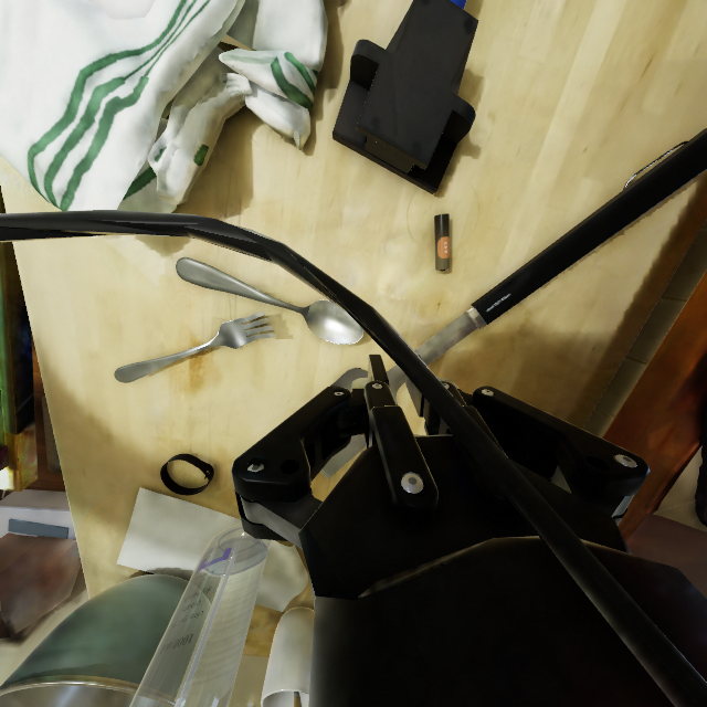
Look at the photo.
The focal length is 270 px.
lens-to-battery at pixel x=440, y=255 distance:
0.258 m.
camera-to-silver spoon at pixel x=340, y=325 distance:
0.287 m.
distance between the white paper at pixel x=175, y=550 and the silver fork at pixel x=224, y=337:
0.361 m.
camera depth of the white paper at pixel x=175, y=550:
0.408 m.
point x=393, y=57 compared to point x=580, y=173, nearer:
Point x=393, y=57.
